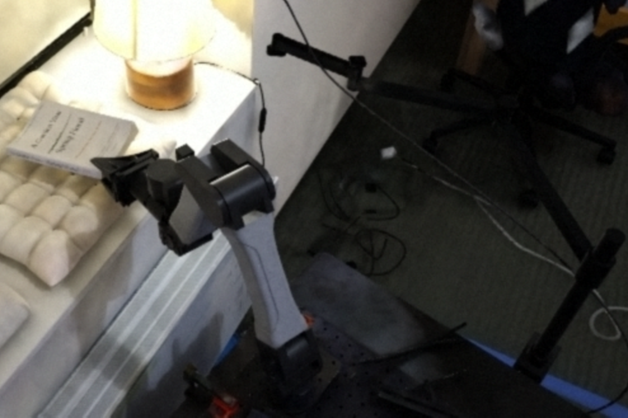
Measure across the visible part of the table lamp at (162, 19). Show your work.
Actual size ≈ 25.6 cm
Endpoints: (94, 12), (216, 26)
Apparent size = √((216 - 94)² + (26 - 12)²) = 123 px
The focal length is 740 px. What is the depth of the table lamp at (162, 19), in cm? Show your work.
Distance from the camera = focal length · actual size / apparent size = 740 · 25.6 / 123 = 154.0 cm
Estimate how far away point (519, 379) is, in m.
1.238
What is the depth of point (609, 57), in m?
2.450
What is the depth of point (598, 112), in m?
2.222
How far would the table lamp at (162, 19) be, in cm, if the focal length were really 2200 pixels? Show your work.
Distance from the camera = focal length · actual size / apparent size = 2200 · 25.6 / 123 = 457.9 cm
